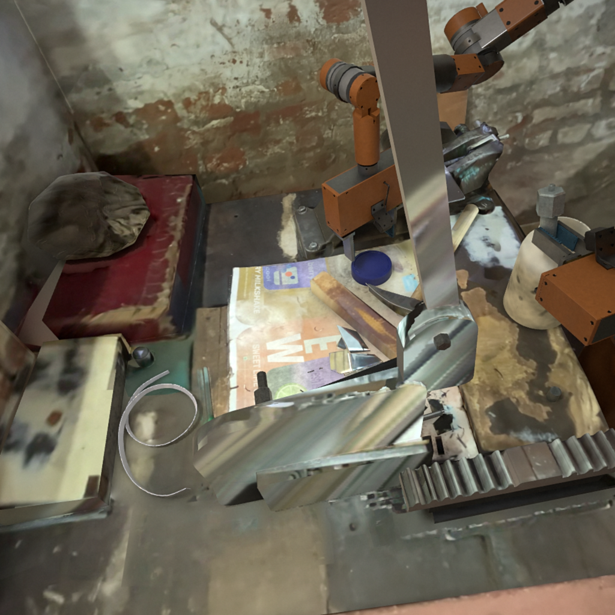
Question: Relative to the camera, is the shiny metal structure at x=311, y=449 farther off than the blue jar lid at x=362, y=269?
Answer: no

Question: How much distance separates the camera from the dark crumpled rag at x=88, y=218? (Unit: cm)
Answer: It's about 89.9 centimeters away.

Question: The shiny metal scrap at x=353, y=343 and pixel x=316, y=255: which of them is farther from the lens?
Answer: It would be pixel x=316, y=255.

Question: Could you work out the distance between the cream topped box at x=72, y=403 and the shiny metal structure at x=311, y=449? (Unit: cm)
Answer: I get 43.9 centimeters.

Question: Please tell me the depth of the cream topped box at x=72, y=403 as seen from the camera. (Unit: cm)
Answer: Its depth is about 79.0 centimeters.

Question: Depth to the brown wooden bar at x=375, y=325, please. (Unit: cm)
Answer: 83.5 centimeters from the camera.

Question: Pixel x=382, y=406 is how far from the camera? (Unit: cm)
Answer: Close to 53.7 centimeters.

